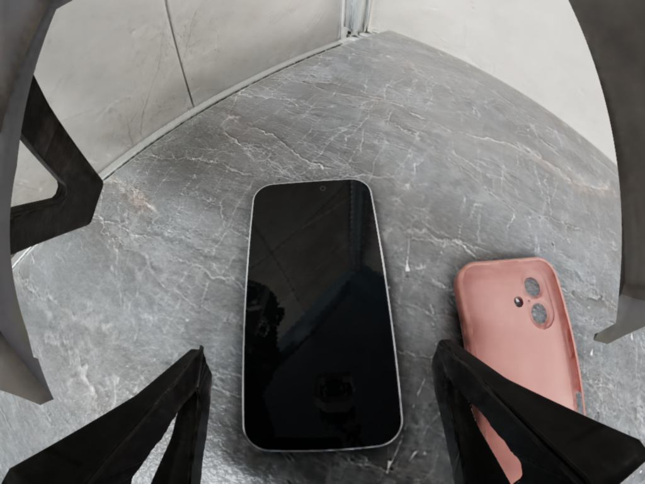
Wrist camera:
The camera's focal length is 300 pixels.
### From point (468,109), how far is the dark phone at (338,348) in inches?
A string stretched from point (468,109) to the dark phone at (338,348) would measure 9.8 inches.

### Which sits further from the lens, point (613,232) or the dark phone at (338,348)?
Between the dark phone at (338,348) and point (613,232), the object deeper in the scene is point (613,232).

### Of point (481,355) and point (400,133), which has the smaller depth?
Checking point (481,355) against point (400,133), the one with less depth is point (481,355).

### Of point (134,295) and point (551,137), which is a longer way from the camera?
For point (134,295) versus point (551,137), the deeper object is point (551,137).

### Point (615,350) or point (468,109), which one's closer?
Weighing point (468,109) against point (615,350) for camera distance, the nearer is point (615,350).

